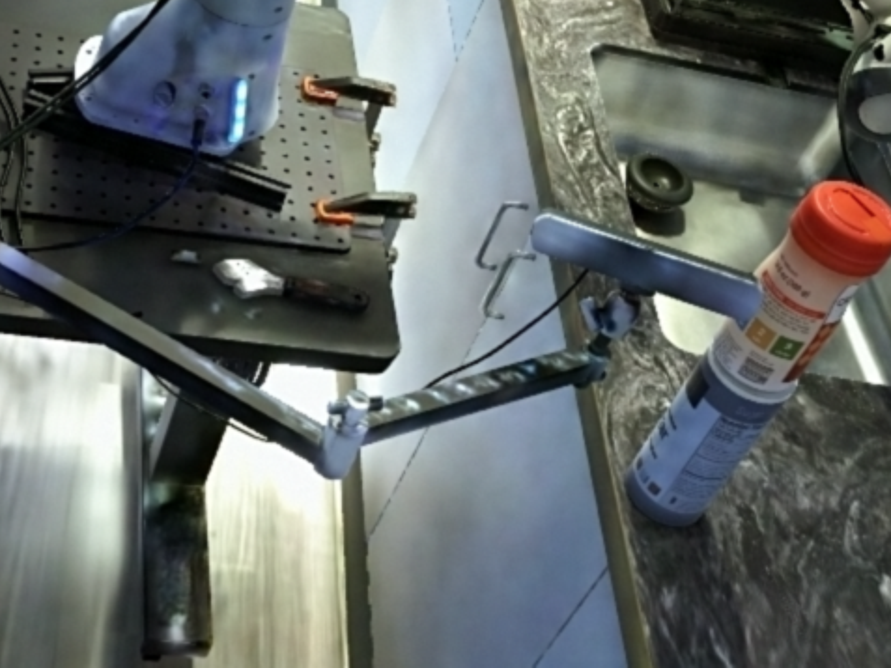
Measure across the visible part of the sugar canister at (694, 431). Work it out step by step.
Physical size: about 7.4 cm
Edges: (665, 412), (741, 462)
Size in the image = sqrt((741 - 665)^2 + (462 - 412)^2) = 91 px
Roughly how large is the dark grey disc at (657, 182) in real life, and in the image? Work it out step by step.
Physical size: about 8.7 cm
Edges: (626, 182), (693, 182)
Size in the image = 693 - 626 = 67 px
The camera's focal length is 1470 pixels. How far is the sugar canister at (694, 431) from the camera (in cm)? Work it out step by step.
Depth = focal length * physical size / size in the image = 1470 * 7.4 / 91 = 119.5 cm
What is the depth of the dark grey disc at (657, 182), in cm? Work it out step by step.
Depth = focal length * physical size / size in the image = 1470 * 8.7 / 67 = 190.9 cm
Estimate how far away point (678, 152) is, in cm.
193.2
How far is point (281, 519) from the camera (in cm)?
224.0
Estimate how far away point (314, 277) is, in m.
1.52
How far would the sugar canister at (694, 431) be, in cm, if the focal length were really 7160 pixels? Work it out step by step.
Depth = focal length * physical size / size in the image = 7160 * 7.4 / 91 = 582.2 cm
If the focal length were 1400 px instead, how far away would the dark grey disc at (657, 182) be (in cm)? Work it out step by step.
Depth = focal length * physical size / size in the image = 1400 * 8.7 / 67 = 181.8 cm
